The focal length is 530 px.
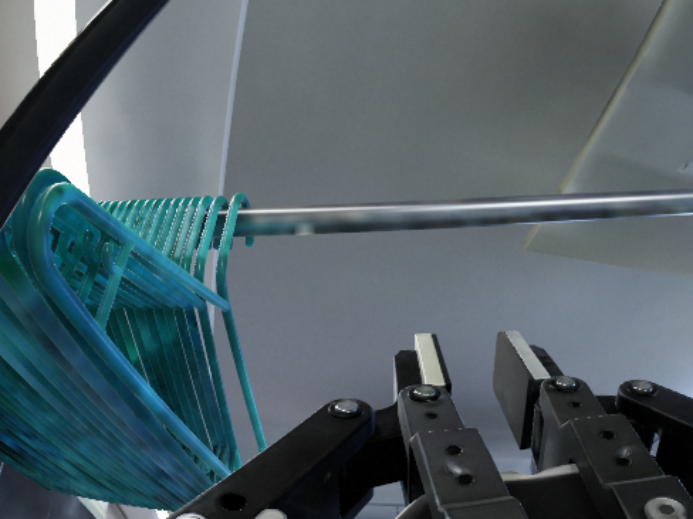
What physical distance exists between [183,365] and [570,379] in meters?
0.363

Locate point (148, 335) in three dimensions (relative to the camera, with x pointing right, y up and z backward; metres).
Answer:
(-0.162, -0.065, -0.411)

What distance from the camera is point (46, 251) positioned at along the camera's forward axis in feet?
0.555

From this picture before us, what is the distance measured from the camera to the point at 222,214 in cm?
44.6

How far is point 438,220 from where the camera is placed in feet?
1.419

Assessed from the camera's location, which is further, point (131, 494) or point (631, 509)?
point (131, 494)

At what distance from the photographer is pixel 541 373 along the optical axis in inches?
5.02

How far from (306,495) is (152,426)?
22.5 centimetres

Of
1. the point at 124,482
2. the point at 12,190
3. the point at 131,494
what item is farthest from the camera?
the point at 131,494

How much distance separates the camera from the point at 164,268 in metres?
0.282

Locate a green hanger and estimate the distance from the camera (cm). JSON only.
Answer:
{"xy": [205, 454], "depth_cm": 31.6}

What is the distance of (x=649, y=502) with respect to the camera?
63 millimetres

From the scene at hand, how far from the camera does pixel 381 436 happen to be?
112 mm

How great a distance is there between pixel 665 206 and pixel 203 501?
1.526 ft

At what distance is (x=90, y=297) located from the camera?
36.9 centimetres

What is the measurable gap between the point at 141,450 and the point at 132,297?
4.39 inches

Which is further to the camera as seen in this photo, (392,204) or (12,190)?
(392,204)

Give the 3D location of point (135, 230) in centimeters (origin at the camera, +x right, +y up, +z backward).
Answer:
(-17.6, 2.1, -41.5)
